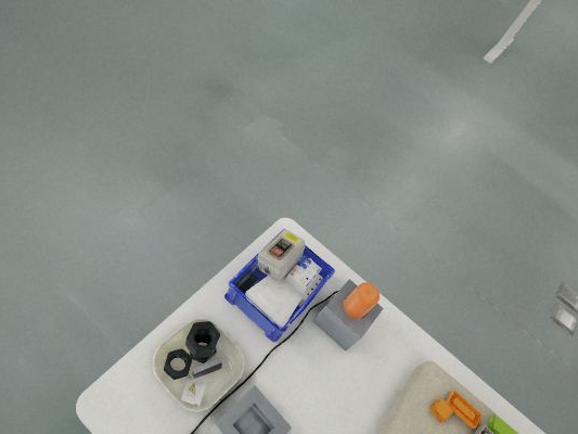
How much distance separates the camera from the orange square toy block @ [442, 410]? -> It's roughly 33 inches from the lens.
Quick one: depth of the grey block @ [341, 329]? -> It's about 34 inches away.
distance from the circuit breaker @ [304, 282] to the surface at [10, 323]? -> Just about 45 inches.
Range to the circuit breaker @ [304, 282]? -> Roughly 35 inches from the viewpoint.
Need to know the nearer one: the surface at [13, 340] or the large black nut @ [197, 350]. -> The large black nut @ [197, 350], I think.
